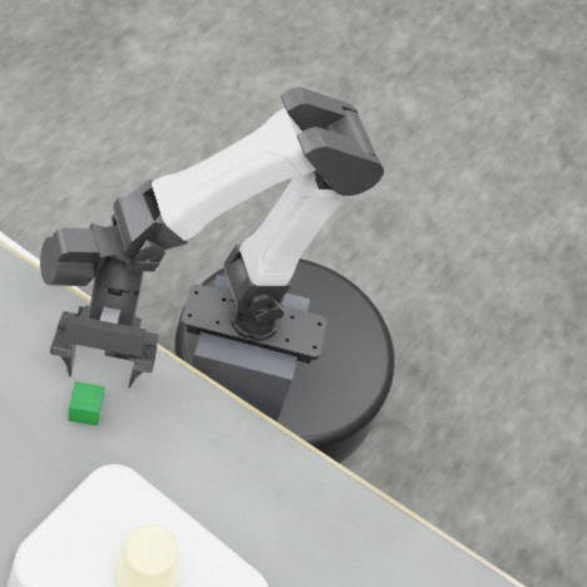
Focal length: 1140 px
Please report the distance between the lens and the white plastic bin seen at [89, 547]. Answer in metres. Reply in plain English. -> The white plastic bin seen at [89, 547] sits 1.30 m from the camera.
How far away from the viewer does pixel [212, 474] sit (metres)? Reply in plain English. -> Pixel [212, 474] is at a depth of 1.47 m.
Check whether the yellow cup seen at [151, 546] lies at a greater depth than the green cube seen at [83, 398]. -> no
